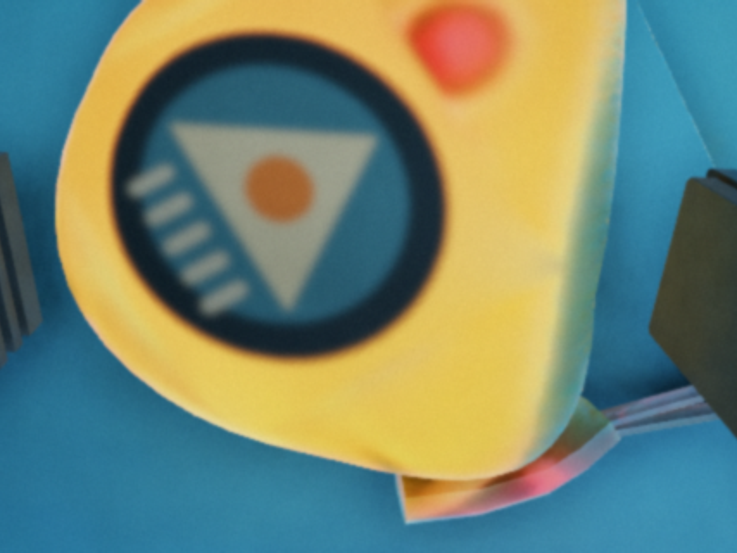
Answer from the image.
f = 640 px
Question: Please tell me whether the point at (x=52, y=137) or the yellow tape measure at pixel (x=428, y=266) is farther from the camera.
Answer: point at (x=52, y=137)

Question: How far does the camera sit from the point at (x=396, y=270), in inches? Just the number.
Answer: 2.5

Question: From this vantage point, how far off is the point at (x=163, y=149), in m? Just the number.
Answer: 0.064

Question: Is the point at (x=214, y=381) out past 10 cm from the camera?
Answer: No.

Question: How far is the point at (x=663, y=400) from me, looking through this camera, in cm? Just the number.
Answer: 9.5

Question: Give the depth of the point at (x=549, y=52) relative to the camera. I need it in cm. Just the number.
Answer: 6.8

